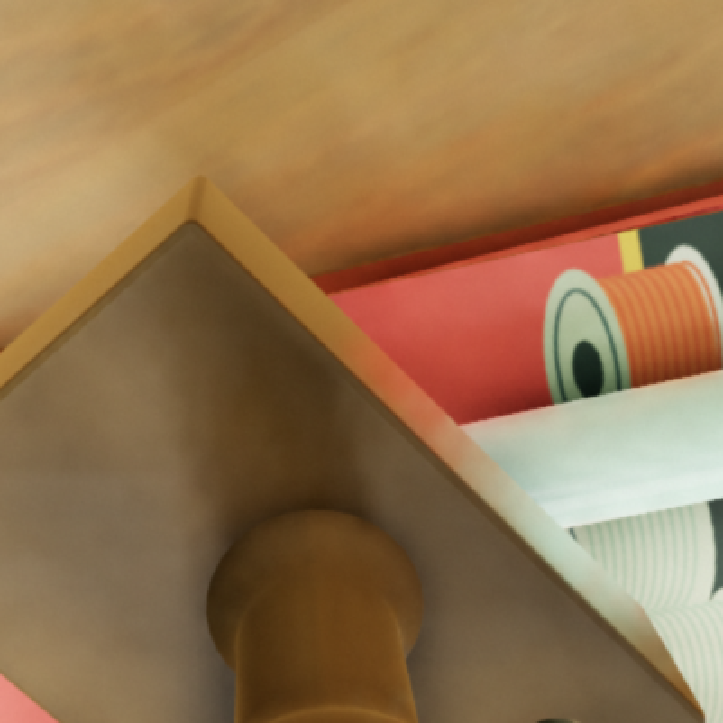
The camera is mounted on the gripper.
The marker at [624, 430] lies at roughly 14.9 centimetres from the camera.
The distance from the camera to pixel [71, 397] comes out to 9.7 centimetres.
The estimated depth of pixel [704, 390] from the camera is 15.0 centimetres.
The marker at [624, 430] and pixel [100, 2] sit about 8.3 centimetres from each other.
For pixel [691, 574] versus pixel [285, 698], the deeper object is pixel [691, 574].
